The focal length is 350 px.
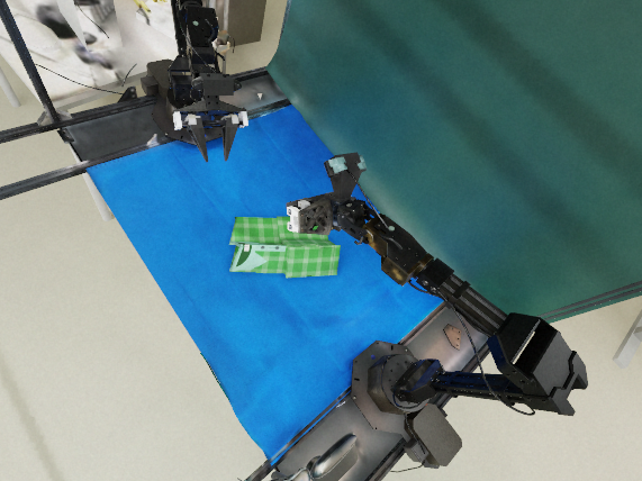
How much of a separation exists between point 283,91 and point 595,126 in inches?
35.52

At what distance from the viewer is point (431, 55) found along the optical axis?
2.754 feet

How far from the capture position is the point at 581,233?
76.0 cm

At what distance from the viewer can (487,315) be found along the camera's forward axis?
0.510 metres

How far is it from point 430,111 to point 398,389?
2.201 feet

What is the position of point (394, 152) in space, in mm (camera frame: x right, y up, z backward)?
(215, 259, -1051)

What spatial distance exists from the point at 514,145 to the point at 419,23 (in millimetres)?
353

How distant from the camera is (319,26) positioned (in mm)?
1056

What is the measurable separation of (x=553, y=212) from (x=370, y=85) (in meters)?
0.574

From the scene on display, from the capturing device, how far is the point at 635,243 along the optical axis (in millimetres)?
695

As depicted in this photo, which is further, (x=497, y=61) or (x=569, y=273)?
(x=569, y=273)

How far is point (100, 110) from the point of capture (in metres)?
0.980

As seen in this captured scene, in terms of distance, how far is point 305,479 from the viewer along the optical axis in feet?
1.803

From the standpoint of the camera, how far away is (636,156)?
63.8 centimetres

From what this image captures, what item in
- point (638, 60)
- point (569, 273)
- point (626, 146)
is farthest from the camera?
point (569, 273)

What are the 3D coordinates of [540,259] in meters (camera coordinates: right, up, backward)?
(0.527, -0.045, -0.854)

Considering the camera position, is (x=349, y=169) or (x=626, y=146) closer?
(x=349, y=169)
